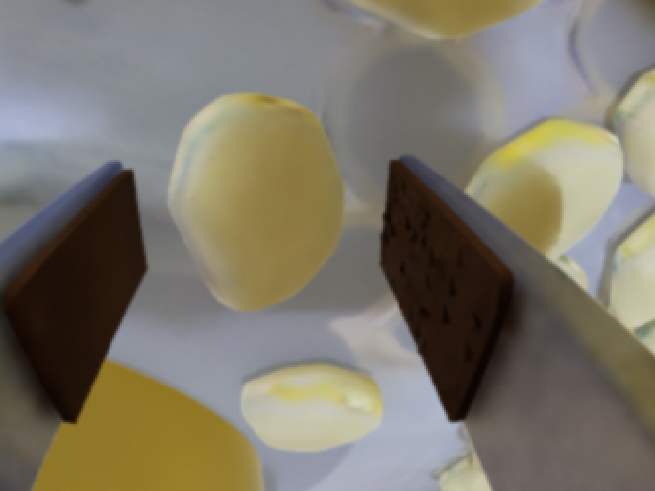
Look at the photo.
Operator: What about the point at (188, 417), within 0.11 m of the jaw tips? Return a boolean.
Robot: true
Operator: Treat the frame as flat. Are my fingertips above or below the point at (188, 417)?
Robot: above
